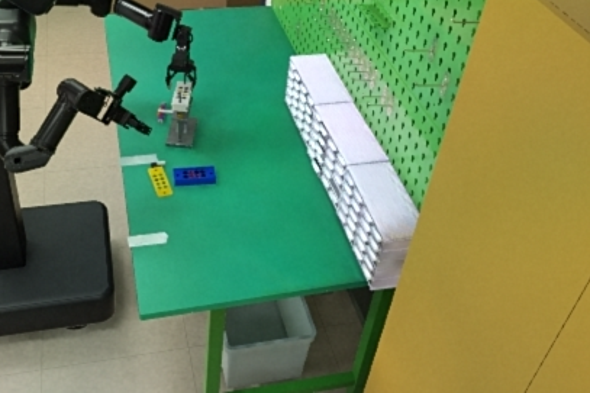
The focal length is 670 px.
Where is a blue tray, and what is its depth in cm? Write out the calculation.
Location: (179, 179)
Endpoints: (174, 177), (215, 174)
Size in the image = √((215 − 174)² + (177 − 174)²) = 41 px
True size ≈ 14.9 cm
Distance = focal length × true size ÷ size in the image = 670 × 14.9 ÷ 41 = 243.5 cm
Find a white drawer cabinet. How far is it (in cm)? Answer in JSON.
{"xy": [331, 138], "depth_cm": 229.4}
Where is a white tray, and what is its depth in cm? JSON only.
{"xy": [184, 106], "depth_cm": 244.2}
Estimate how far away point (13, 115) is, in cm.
201.3
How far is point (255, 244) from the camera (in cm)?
217.7
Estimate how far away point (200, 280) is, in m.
2.048
